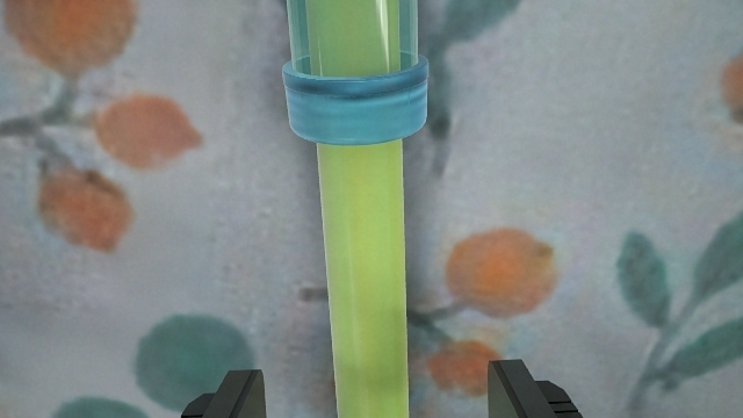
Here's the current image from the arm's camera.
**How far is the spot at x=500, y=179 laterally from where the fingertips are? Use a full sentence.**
The horizontal offset in the image from the tool tip to the spot at x=500, y=179 is 31 mm right.

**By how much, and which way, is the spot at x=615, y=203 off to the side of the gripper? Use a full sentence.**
The lateral shift required before the jaws line up with the spot at x=615, y=203 is 61 mm right.

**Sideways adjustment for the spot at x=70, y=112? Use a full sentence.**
Centering the tool tip on the spot at x=70, y=112 calls for a sideways translation of 73 mm left.

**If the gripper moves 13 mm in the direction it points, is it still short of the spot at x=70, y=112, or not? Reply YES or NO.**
YES

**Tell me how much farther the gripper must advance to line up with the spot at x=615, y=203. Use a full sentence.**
The approach depth from the fingertips to the spot at x=615, y=203 is about 34 mm.

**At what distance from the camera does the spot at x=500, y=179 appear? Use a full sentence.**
In camera coordinates, the spot at x=500, y=179 has a depth of 173 mm.

